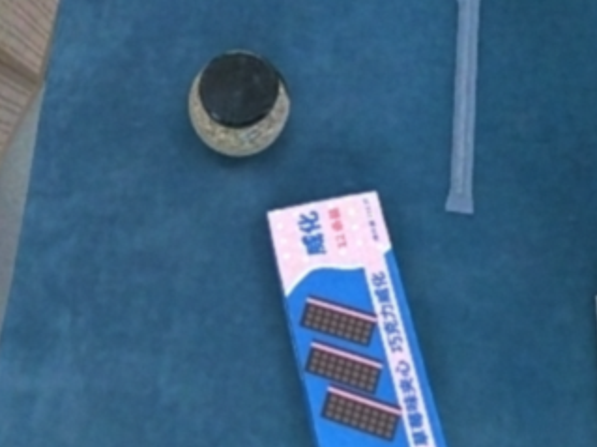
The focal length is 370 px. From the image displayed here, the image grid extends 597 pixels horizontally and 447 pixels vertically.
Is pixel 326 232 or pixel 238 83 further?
pixel 326 232

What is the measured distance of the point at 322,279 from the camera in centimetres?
35.3

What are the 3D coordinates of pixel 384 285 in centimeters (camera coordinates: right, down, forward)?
(6.1, 4.5, 36.3)

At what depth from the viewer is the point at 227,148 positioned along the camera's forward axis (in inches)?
12.98

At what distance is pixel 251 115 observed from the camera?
29.2 cm

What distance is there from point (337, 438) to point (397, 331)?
0.324 ft

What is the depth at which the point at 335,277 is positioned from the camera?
1.164 ft

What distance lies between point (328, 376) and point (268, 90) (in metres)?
0.243

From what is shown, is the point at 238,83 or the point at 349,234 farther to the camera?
the point at 349,234

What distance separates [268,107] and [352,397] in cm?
24.7

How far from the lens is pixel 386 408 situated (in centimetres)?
36.6

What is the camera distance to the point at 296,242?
1.139 feet

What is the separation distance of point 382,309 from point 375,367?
4.7cm

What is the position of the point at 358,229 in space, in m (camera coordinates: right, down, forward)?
(0.043, -0.001, 0.357)

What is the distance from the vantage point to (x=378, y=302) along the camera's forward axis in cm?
36.2

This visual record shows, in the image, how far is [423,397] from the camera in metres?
0.371
